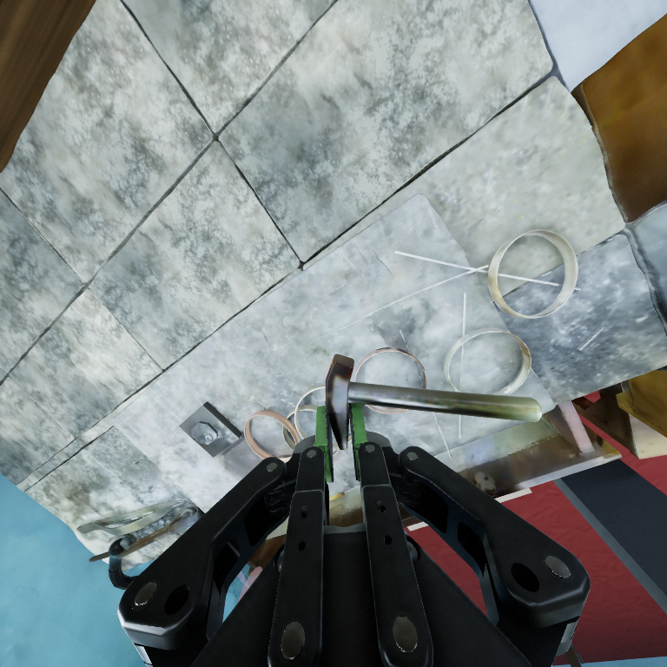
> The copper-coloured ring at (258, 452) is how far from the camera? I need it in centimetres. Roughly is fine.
24 cm
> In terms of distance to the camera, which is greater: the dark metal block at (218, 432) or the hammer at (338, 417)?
the dark metal block
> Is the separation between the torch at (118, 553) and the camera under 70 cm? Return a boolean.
true
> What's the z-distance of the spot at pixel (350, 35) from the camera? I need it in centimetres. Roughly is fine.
15 cm
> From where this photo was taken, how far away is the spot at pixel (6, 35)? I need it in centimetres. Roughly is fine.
20 cm
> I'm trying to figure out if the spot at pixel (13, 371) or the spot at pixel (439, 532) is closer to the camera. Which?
the spot at pixel (439, 532)
